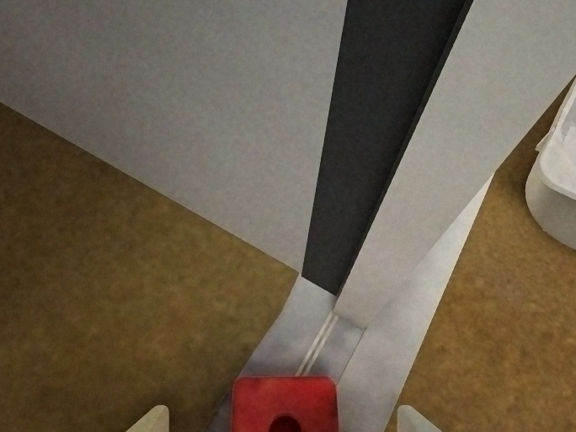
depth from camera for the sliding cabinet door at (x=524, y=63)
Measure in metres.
0.057 metres.
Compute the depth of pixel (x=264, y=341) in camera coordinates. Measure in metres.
0.182 metres.
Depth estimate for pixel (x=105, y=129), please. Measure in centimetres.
18.4 centimetres.
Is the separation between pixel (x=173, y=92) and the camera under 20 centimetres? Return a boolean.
True
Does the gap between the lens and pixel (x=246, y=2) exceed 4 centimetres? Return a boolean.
True
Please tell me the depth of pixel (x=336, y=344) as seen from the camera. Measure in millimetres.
183 millimetres.
